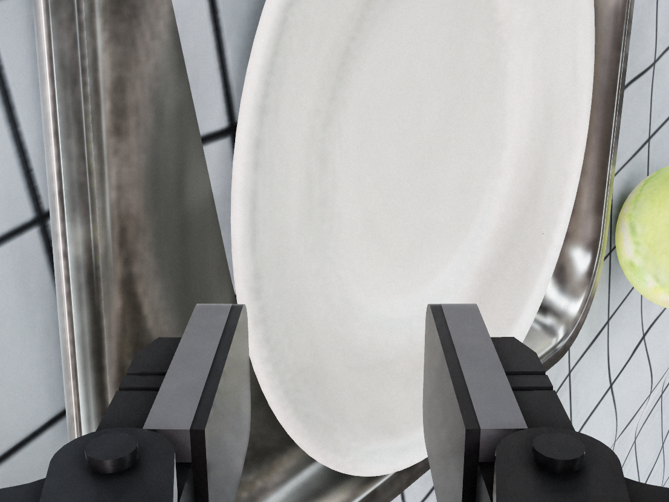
> closer one? the spot at (449, 466) / the spot at (603, 359)
Answer in a sentence.
The spot at (449, 466) is in front.
> Can you tell if the spot at (58, 492) is closer to the camera than the spot at (425, 64)? Answer yes or no.
yes
> Of the spot at (355, 36) and the spot at (57, 23), which has the smaller depth? Tell me briefly.
The spot at (57, 23).
> How far off is the spot at (349, 303) from whoever took this picture? Tell me briefly.
Looks like 240 mm.
> Estimate the true distance between the spot at (349, 303) and the spot at (57, 23). Tell me briefly.
About 121 mm, straight-line.
> Measure the spot at (58, 492) to the spot at (449, 466), straight line. Tell me briefly.
Somewhere around 46 mm.
